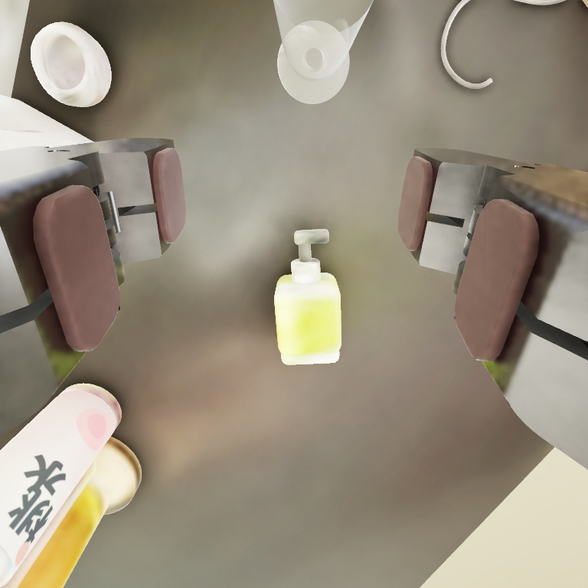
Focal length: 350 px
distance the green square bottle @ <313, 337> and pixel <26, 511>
238 mm
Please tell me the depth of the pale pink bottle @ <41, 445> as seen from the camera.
285 mm
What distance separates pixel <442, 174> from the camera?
105 mm
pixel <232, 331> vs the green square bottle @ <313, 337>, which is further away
pixel <232, 331>
